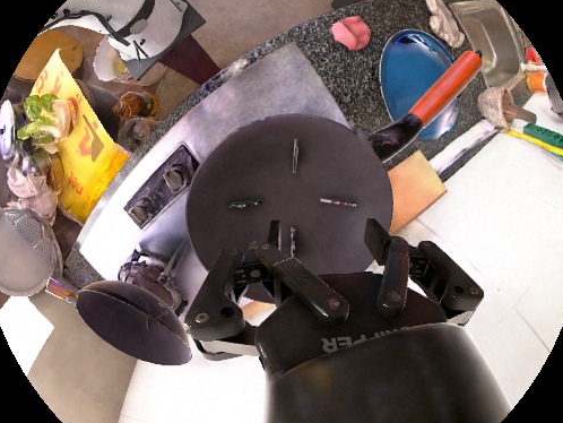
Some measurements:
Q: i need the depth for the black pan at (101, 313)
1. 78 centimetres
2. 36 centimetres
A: 2.
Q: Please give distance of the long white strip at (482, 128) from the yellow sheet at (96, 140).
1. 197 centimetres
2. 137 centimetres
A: 2.
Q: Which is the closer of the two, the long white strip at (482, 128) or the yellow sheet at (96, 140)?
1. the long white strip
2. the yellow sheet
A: 1.
